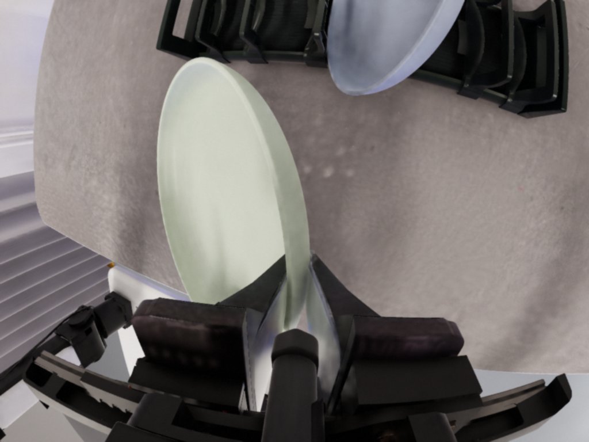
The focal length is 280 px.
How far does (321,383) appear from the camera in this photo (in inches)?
3.17

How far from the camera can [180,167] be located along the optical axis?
9.24 inches

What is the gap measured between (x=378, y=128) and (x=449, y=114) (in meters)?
0.079

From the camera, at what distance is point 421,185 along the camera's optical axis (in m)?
0.270

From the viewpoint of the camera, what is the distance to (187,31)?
0.848 ft

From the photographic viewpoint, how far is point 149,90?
0.332 metres

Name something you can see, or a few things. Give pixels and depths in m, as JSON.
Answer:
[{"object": "green plate", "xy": [205, 179], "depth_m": 0.205}]

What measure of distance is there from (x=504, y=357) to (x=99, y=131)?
72.3 cm

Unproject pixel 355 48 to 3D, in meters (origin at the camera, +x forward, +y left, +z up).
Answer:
(0.231, -0.059, 0.167)

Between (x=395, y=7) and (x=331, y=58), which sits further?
(x=331, y=58)

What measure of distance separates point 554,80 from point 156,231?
51.2 centimetres

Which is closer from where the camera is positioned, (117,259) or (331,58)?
(331,58)

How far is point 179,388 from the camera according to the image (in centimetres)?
5.4

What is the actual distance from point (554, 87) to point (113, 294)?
0.701 metres

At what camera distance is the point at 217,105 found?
168 millimetres

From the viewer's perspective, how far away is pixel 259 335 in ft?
0.237

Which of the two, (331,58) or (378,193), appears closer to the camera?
(331,58)

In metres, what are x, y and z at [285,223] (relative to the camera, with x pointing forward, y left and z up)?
(0.096, 0.003, -0.001)
